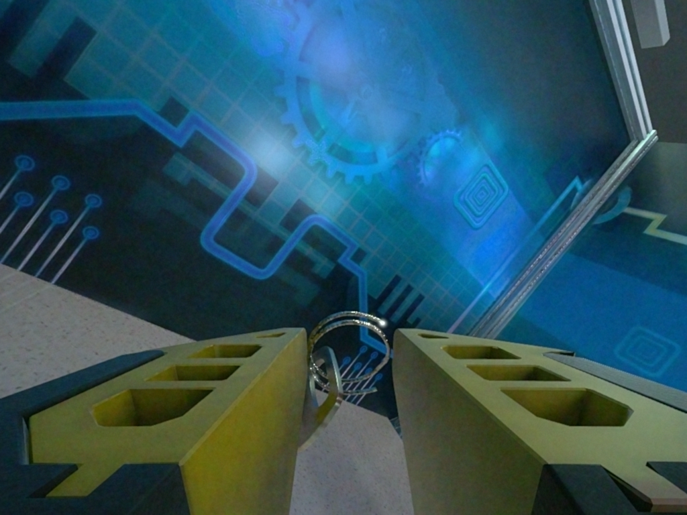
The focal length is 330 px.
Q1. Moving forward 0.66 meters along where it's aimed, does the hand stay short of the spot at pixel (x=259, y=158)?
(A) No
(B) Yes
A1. (A)

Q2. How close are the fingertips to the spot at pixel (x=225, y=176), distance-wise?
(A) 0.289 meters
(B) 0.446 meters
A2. (B)

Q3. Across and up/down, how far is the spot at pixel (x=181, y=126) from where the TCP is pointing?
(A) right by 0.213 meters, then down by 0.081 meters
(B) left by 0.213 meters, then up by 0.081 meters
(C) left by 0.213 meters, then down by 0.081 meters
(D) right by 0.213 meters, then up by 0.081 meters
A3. (B)

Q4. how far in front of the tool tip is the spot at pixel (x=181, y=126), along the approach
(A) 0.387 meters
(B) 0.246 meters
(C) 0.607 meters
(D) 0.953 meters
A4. (A)

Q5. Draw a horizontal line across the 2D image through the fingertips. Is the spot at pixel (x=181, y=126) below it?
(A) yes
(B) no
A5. (B)

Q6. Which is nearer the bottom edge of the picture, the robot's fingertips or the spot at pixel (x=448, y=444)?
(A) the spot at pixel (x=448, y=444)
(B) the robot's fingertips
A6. (A)

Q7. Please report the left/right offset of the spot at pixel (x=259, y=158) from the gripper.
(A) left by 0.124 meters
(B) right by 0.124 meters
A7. (A)

